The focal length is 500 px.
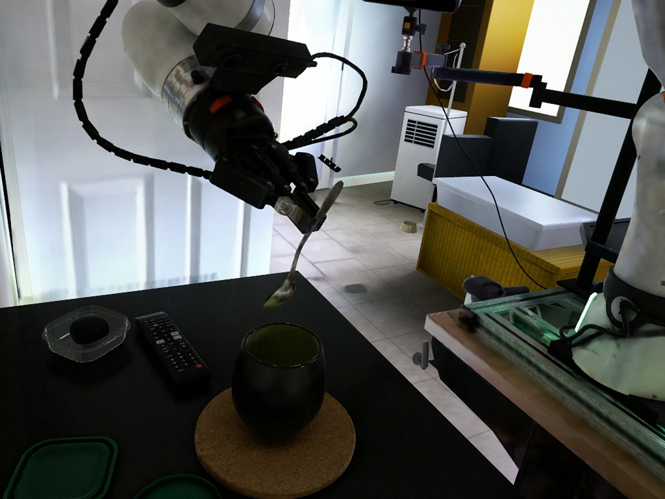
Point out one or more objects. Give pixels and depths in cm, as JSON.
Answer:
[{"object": "black remote control", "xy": [188, 366], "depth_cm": 64.6}, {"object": "silver spoon", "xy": [279, 296], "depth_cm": 52.0}, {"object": "black mug", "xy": [282, 384], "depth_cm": 51.1}]

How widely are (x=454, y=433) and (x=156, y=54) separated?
0.565 meters

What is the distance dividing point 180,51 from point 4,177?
73.9 centimetres

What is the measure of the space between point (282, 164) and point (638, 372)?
53.6 centimetres

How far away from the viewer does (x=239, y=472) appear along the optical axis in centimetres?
51.5

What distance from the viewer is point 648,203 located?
2.084ft

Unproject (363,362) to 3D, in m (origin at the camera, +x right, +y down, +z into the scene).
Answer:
(0.046, 0.166, 0.737)

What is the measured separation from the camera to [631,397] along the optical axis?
0.659 metres

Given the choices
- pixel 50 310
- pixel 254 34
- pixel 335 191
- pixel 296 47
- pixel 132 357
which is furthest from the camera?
pixel 50 310

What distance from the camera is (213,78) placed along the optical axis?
1.684 feet

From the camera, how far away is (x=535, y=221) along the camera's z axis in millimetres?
2196

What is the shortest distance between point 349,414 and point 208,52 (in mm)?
446

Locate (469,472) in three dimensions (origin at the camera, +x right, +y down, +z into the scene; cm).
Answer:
(15.4, 25.2, 56.5)

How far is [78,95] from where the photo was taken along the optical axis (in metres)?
0.453

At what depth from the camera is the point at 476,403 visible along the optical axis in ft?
2.808

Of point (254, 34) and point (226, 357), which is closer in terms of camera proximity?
point (254, 34)

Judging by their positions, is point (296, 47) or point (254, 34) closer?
point (254, 34)

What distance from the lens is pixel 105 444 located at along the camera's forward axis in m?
0.539
